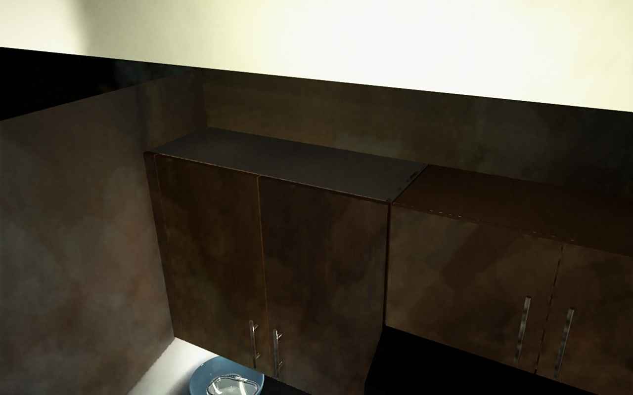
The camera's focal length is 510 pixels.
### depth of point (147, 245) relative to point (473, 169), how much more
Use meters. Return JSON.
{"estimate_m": 0.29}

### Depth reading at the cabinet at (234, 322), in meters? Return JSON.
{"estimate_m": 1.79}

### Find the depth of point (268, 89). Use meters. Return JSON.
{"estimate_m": 1.75}

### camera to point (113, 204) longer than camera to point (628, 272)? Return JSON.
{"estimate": true}

